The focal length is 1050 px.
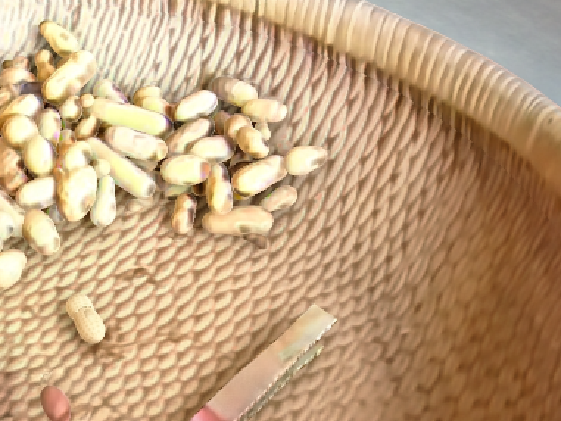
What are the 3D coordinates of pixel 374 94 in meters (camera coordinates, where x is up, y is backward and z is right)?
(0.064, -0.586, 0.052)

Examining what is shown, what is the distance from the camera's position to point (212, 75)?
0.612 m

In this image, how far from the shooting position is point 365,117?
58.9 cm

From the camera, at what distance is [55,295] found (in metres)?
0.506

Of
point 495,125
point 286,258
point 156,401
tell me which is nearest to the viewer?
point 156,401

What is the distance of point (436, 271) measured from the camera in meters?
0.549

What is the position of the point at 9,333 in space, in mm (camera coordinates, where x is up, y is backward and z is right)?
(-57, -479, -125)

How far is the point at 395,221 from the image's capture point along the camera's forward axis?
0.571 metres

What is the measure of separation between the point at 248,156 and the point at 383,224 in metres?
0.085

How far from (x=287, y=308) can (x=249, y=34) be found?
0.557 ft

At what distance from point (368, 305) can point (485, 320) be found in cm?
6.1

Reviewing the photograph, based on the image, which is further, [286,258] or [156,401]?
[286,258]

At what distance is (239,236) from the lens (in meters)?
0.572

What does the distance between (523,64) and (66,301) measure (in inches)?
48.42

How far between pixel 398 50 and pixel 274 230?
0.386ft

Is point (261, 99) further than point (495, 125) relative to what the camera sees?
Yes

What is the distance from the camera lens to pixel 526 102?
1.693 feet

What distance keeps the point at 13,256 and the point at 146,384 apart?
0.094 m

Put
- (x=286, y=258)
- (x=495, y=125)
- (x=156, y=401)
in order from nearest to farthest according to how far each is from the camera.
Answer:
(x=156, y=401) < (x=495, y=125) < (x=286, y=258)

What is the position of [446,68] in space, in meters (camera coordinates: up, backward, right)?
(0.073, -0.547, 0.085)

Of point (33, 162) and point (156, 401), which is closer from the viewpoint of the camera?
point (156, 401)

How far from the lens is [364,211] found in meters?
0.580

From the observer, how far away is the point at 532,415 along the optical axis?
46.7 cm
